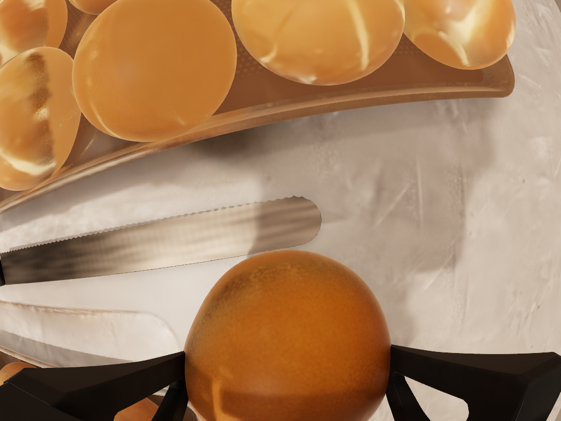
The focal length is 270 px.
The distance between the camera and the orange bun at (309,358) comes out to 7.5 cm.
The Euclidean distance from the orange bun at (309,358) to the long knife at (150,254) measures 12.6 cm.
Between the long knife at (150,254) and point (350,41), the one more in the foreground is point (350,41).
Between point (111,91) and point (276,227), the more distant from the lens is point (276,227).
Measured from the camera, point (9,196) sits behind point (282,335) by 8.2 cm.
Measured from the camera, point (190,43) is 10.1 cm away.
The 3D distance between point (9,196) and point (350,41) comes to 29.1 cm.
